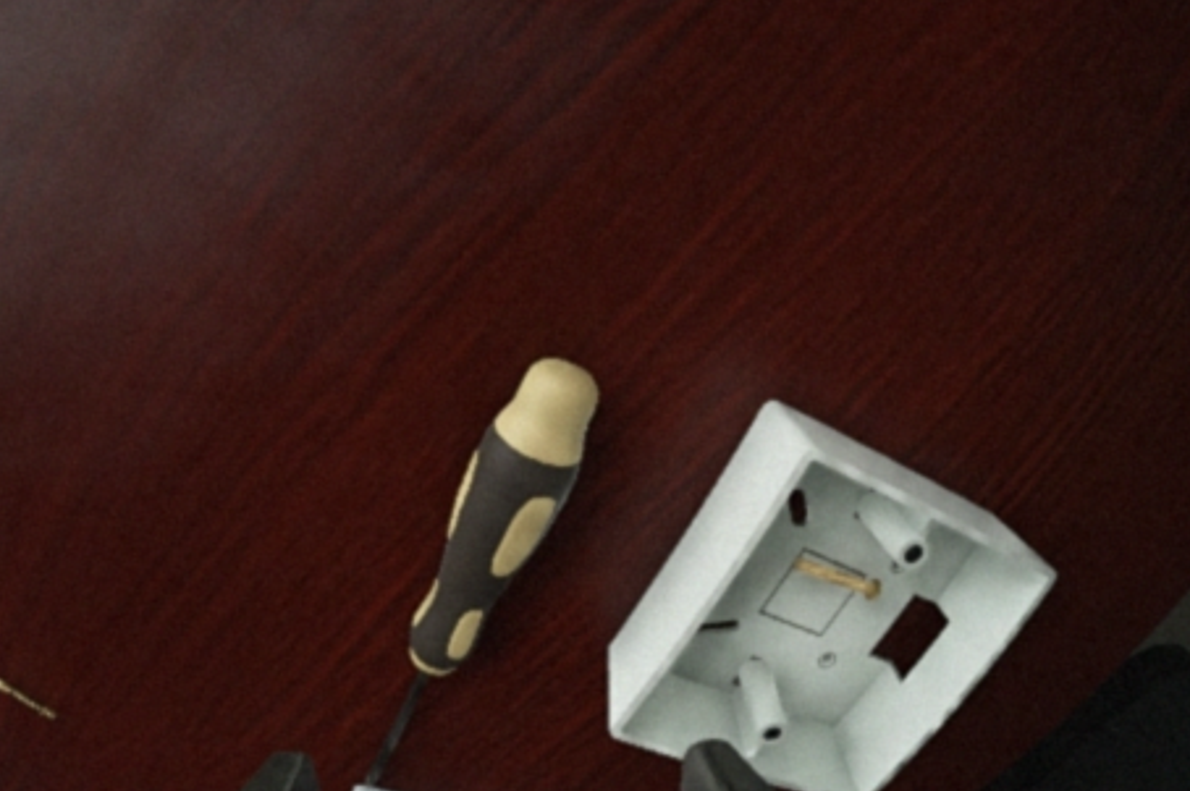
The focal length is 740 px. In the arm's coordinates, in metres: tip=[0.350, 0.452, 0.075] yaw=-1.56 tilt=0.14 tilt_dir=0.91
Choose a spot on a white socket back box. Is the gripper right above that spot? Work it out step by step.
White socket back box: pixel (748, 703)
Where the gripper would land: (528, 513)
Offset right in the picture ≈ 0.062 m
Offset up in the picture ≈ -0.064 m
Picture right, in the arm's axes = (cos(yaw), sin(yaw)) = (cos(-1.56), sin(-1.56)) = (0.011, -1.000)
Picture up, in the arm's axes = (-sin(yaw), cos(yaw)) = (1.000, 0.011)
Move = offset right * picture right + offset up * picture up = 0.062 * (0.011, -1.000) + (-0.064) * (1.000, 0.011) = (-0.063, -0.063) m
Goal = tip + move = (0.350, 0.452) + (-0.063, -0.063) = (0.287, 0.389) m
Distance to move = sqrt((-0.063)^2 + (-0.063)^2) = 0.089 m
Lined up (within 0.02 m)? 0.089 >= 0.02, so no
